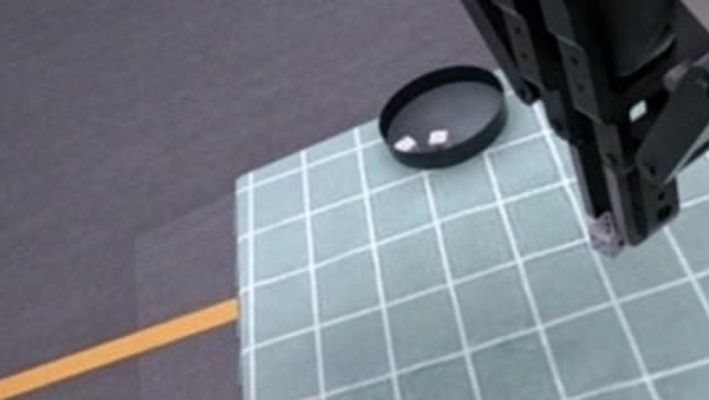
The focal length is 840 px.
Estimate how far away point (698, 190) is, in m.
0.445
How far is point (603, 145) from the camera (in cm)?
25.7
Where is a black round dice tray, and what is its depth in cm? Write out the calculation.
Pixel: (449, 109)
Edge pixels: (381, 139), (505, 97)
Size in the image = √((505 - 381)² + (139 - 97)²) = 131 px
Actual size ≈ 8.4 cm
Depth = focal length · actual size / size in the image = 840 · 8.4 / 131 = 53.9 cm
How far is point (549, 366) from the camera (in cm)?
40.5
